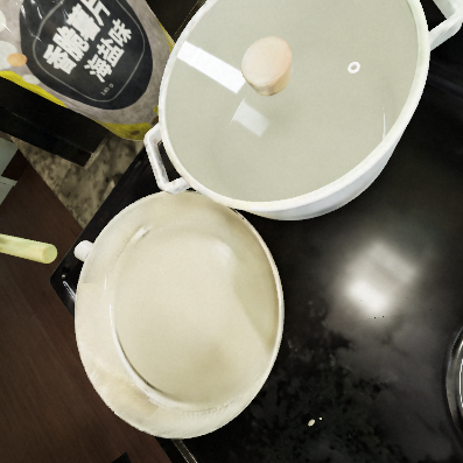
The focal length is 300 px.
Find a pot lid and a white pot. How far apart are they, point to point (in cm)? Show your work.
Pot lid: pixel (297, 141), depth ≈ 25.5 cm
White pot: pixel (453, 16), depth ≈ 23.5 cm
Gap in the image plane ≈ 15.0 cm
Depth gap = 25.5 - 23.5 = 2.0 cm
Straight-line distance = √(gap in the image plane² + depth gap²) = √(15.0² + 2.0²) = 15.1 cm
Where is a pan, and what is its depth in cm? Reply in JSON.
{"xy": [218, 292], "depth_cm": 38.2}
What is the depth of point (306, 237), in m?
0.37
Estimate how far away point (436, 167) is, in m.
0.32
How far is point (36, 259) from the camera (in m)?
0.45
